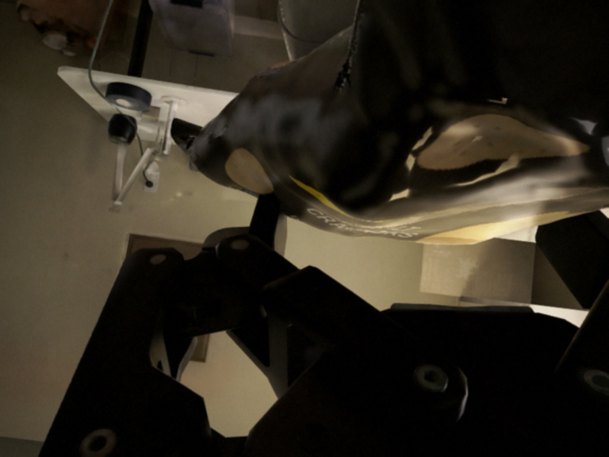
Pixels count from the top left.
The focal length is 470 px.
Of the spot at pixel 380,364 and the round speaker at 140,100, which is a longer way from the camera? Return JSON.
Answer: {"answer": "round speaker at 140,100"}
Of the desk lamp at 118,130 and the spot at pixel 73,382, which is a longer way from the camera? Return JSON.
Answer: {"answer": "desk lamp at 118,130"}
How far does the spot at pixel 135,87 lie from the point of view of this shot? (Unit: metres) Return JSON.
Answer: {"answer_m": 1.652}
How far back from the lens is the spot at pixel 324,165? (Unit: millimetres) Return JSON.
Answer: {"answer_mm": 77}
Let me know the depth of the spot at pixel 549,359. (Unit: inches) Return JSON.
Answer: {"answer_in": 3.4}
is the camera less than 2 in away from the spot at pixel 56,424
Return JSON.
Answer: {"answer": false}
